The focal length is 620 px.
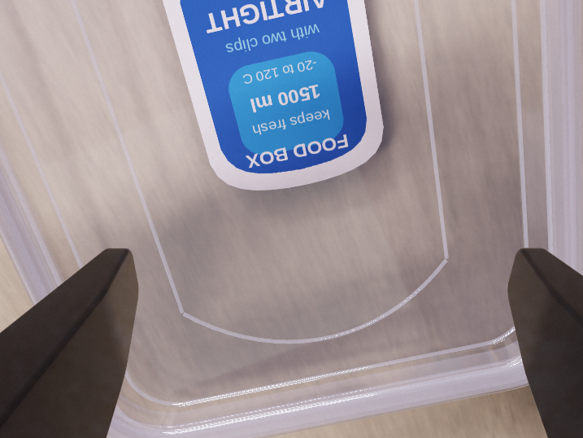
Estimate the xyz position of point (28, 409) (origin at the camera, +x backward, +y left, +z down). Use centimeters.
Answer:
(-7.2, 3.0, 2.2)

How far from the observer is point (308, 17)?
0.13 metres

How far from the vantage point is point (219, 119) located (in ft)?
0.45

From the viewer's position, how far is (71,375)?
0.08 meters

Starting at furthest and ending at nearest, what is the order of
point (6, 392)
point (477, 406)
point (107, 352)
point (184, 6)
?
point (477, 406) → point (184, 6) → point (107, 352) → point (6, 392)

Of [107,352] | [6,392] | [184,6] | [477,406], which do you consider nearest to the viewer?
[6,392]

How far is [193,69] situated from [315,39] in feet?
0.09

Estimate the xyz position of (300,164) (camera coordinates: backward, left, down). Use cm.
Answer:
(-14.3, -0.2, -1.3)

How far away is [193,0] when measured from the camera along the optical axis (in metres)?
0.13

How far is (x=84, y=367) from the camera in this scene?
86mm

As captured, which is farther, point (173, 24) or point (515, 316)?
point (173, 24)

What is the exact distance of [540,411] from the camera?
9.6cm

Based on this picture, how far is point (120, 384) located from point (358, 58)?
0.267 ft

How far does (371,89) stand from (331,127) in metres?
0.01

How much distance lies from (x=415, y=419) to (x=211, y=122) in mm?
116

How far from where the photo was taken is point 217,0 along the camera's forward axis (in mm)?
127

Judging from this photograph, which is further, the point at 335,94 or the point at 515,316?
the point at 335,94

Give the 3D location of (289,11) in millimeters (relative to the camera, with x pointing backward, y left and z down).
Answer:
(-128, 0, -43)

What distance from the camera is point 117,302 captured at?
96mm

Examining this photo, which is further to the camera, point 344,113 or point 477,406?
point 477,406

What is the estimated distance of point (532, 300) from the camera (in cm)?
9.7

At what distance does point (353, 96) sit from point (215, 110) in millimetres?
31

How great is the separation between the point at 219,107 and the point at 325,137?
0.081ft
